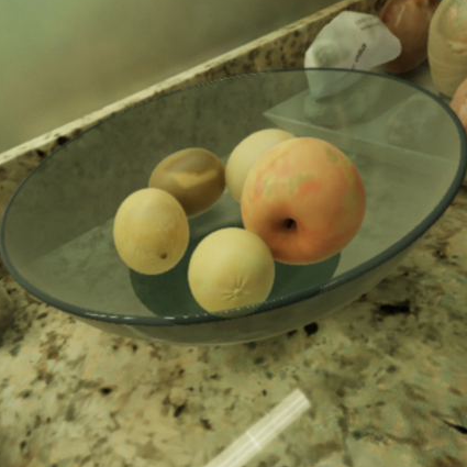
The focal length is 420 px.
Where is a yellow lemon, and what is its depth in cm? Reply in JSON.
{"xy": [240, 275], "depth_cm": 24.4}
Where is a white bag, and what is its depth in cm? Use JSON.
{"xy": [365, 48], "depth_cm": 42.9}
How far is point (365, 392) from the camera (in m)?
0.238
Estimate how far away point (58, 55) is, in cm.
37.0
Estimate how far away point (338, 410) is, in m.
0.234
